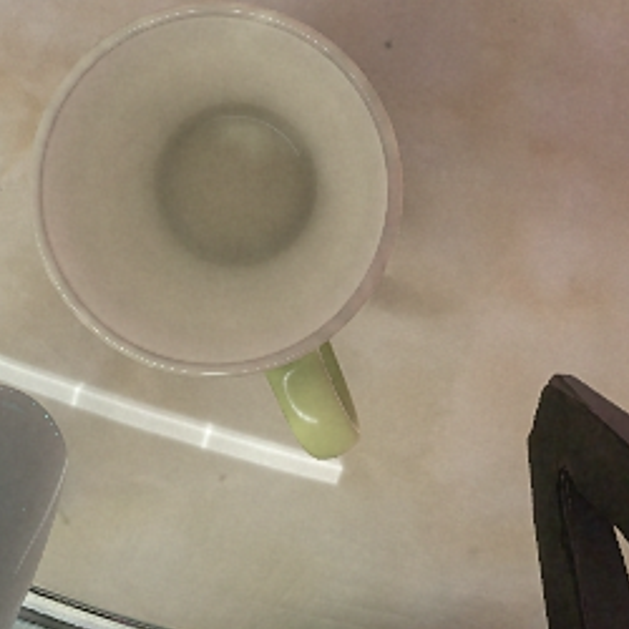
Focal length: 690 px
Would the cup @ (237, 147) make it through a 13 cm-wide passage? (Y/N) Y
